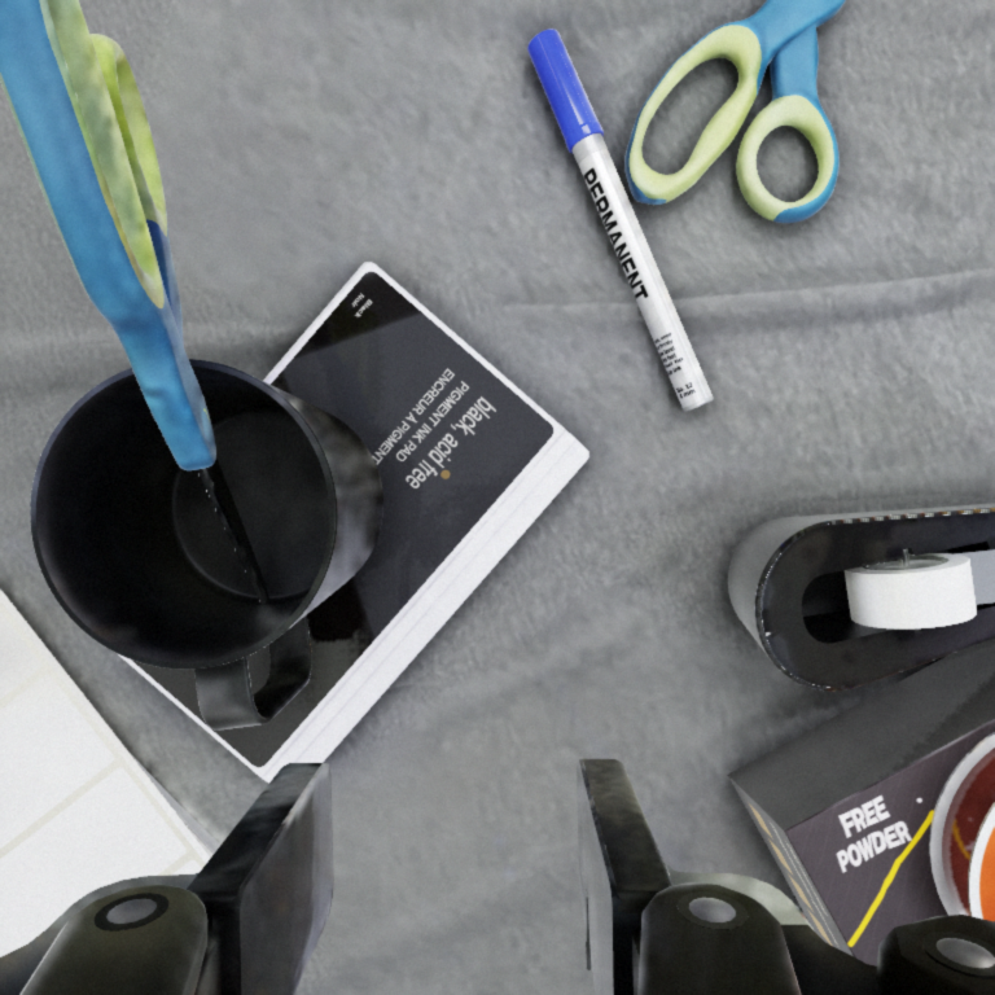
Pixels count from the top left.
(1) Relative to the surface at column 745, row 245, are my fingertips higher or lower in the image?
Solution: lower
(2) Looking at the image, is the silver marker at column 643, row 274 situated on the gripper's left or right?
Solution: right
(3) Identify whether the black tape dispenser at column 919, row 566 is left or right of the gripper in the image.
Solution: right
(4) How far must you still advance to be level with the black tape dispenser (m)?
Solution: 0.157m
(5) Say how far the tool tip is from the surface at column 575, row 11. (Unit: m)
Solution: 0.329m
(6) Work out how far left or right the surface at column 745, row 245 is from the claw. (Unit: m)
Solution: right by 0.112m
